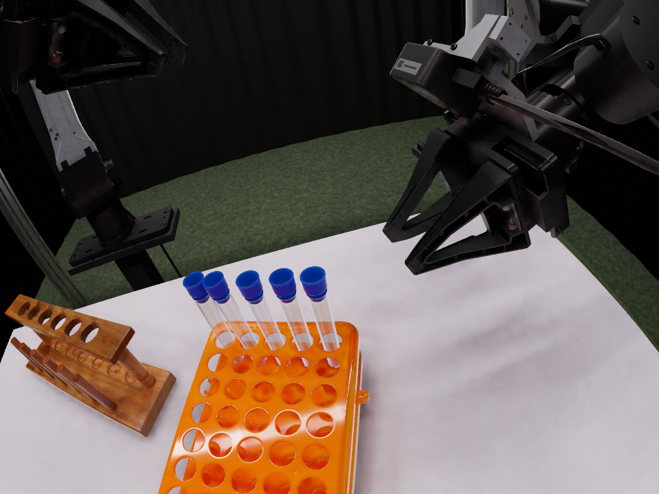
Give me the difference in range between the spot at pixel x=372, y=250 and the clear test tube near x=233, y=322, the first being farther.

Approximately 0.15 m.

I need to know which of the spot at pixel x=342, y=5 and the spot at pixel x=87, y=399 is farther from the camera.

The spot at pixel x=342, y=5.

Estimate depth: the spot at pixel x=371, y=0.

Approximately 1.63 m.

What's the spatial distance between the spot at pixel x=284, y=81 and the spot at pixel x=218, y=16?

Approximately 0.55 m.

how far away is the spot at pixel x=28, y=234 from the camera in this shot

Approximately 0.99 m.

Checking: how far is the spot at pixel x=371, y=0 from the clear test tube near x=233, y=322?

Approximately 2.03 m.

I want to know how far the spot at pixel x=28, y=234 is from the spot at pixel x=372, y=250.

Approximately 1.34 m.

